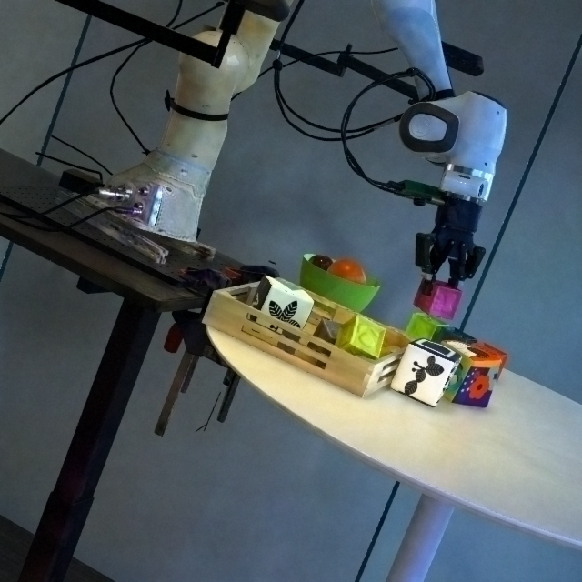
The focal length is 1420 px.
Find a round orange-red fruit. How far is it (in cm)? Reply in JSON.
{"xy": [338, 269], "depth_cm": 252.2}
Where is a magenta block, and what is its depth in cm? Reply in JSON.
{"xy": [435, 306], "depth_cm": 244.1}
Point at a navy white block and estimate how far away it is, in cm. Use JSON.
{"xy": [426, 378], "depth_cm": 222.3}
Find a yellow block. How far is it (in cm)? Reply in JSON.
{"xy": [358, 337], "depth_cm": 214.4}
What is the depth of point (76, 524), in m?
2.809
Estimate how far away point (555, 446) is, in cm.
229.0
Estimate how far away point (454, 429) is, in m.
2.156
